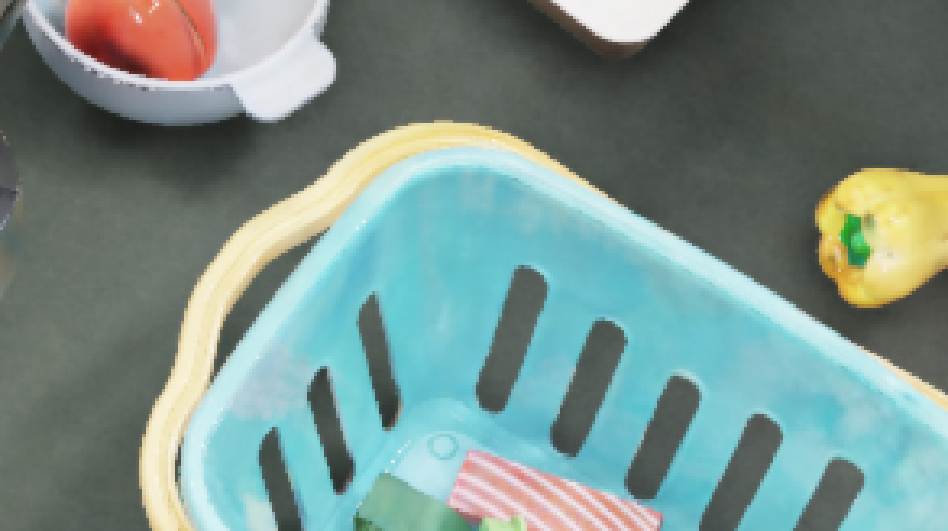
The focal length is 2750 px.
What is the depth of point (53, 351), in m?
1.016
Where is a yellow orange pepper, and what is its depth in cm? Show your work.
Pixel: (910, 221)
Endpoints: (861, 172), (927, 281)
Span in pixels = √((927 - 861)² + (281 - 172)²) = 127 px
True span ≈ 4.7 cm
Distance from the camera = focal length × true span / span in pixels = 2750 × 4.7 / 127 = 101.8 cm
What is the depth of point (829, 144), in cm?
107.9
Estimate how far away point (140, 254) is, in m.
1.033
